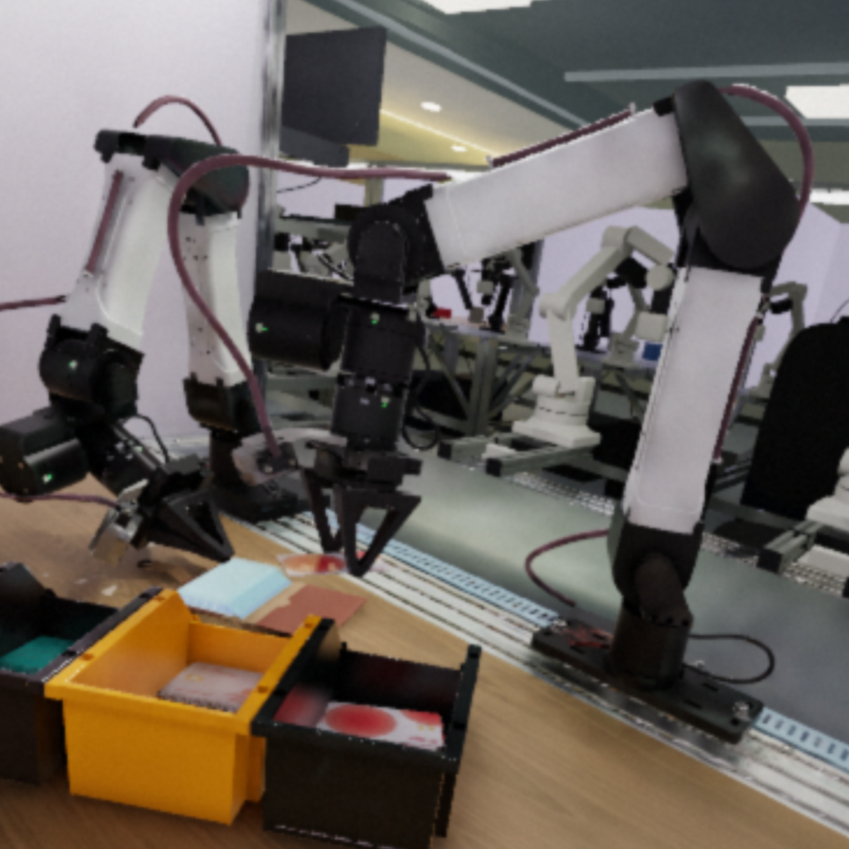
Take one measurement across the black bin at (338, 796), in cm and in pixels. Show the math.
True span: about 12.0 cm
Opposite edges: (255, 716), (462, 755)
Apparent span = sqrt((462 - 255)^2 + (755 - 716)^2) = 211 px
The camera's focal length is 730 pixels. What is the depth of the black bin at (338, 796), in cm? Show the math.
Depth = focal length * true span / apparent span = 730 * 12.0 / 211 = 41.5 cm
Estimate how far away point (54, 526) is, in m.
0.818
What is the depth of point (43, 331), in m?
1.028
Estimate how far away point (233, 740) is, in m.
0.420
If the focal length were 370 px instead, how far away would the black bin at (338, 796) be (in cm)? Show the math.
Depth = focal length * true span / apparent span = 370 * 12.0 / 211 = 21.0 cm
